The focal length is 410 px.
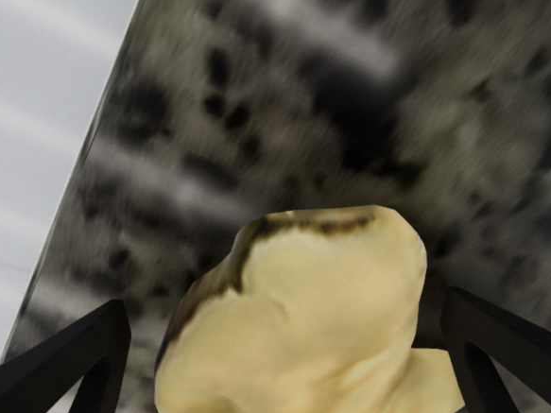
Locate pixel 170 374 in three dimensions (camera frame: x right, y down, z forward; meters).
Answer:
(-0.025, 0.041, 0.098)

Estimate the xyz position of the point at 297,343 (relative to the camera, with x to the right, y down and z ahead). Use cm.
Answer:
(0.5, 2.9, 8.7)

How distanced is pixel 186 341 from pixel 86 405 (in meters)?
0.028

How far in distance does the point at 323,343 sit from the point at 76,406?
6.1 centimetres

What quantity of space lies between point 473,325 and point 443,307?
0.058 feet

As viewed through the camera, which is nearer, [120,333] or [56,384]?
[56,384]

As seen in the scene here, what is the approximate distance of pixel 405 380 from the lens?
0.113 m

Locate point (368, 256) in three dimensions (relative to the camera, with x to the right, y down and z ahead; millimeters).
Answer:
(20, 11, 89)

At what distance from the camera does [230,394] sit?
9.1cm

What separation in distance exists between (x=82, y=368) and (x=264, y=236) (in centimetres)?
4.9

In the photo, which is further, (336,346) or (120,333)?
(120,333)

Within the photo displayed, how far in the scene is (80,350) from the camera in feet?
0.291

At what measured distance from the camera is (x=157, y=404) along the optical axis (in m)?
0.106

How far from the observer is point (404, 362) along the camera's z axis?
10.9 cm

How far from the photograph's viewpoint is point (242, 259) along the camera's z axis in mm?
93

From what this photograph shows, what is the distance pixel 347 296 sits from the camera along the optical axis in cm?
8.8

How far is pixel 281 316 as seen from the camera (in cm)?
9.0

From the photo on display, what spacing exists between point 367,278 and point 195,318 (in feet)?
0.137

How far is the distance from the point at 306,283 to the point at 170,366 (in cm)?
4.0

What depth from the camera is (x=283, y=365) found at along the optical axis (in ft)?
0.286
